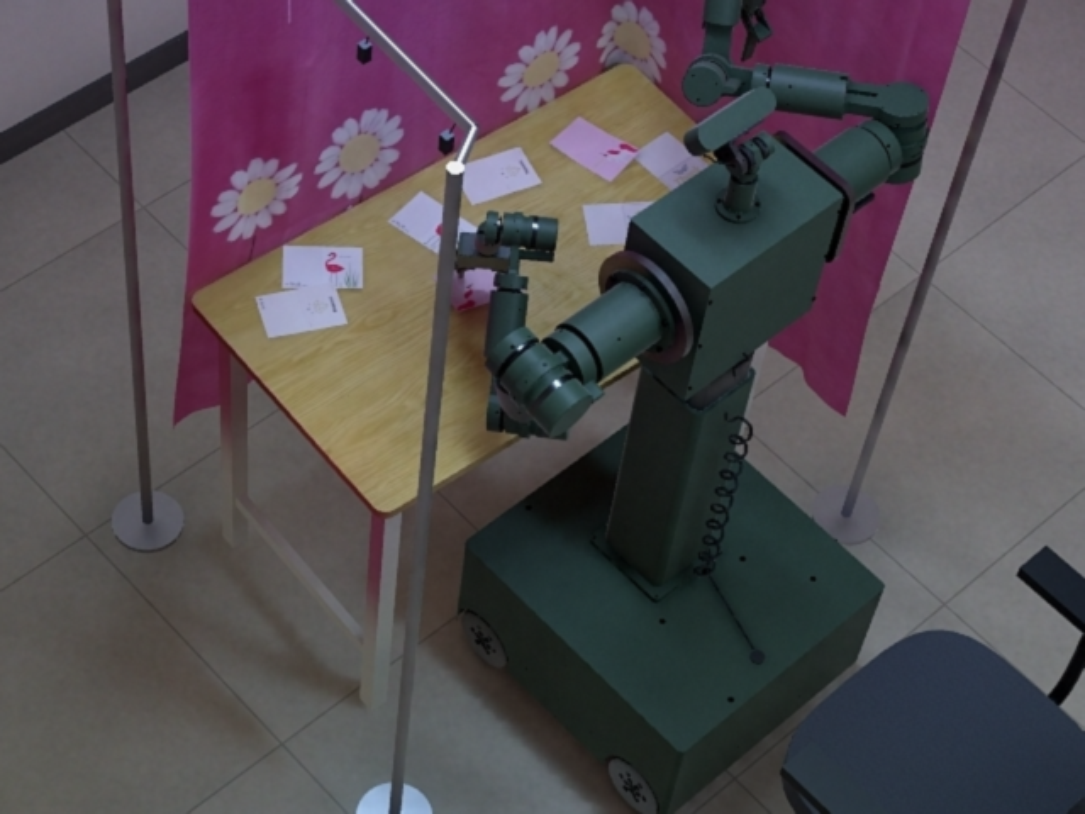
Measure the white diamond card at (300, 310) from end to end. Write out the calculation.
Real size ≈ 14.1 cm
Edge pixels: (261, 318), (340, 302)
Size in pixels = √((340 − 261)² + (318 − 302)²) = 81 px
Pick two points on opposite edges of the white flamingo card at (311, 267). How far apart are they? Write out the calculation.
Real size ≈ 13.7 cm
Edge pixels: (283, 267), (362, 267)
Size in pixels = 362 − 283 = 79 px
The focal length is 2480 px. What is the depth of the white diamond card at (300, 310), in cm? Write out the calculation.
Distance = focal length × real size ÷ size in pixels = 2480 × 14.1 ÷ 81 = 431.7 cm
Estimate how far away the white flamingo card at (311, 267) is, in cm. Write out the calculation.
Distance = focal length × real size ÷ size in pixels = 2480 × 13.7 ÷ 79 = 430.1 cm
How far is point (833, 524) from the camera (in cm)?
500.9
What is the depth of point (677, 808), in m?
4.542
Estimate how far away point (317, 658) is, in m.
4.730
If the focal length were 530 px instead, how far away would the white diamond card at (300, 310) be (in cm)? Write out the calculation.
Distance = focal length × real size ÷ size in pixels = 530 × 14.1 ÷ 81 = 92.3 cm
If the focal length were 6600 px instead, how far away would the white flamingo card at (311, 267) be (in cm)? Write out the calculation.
Distance = focal length × real size ÷ size in pixels = 6600 × 13.7 ÷ 79 = 1144.6 cm
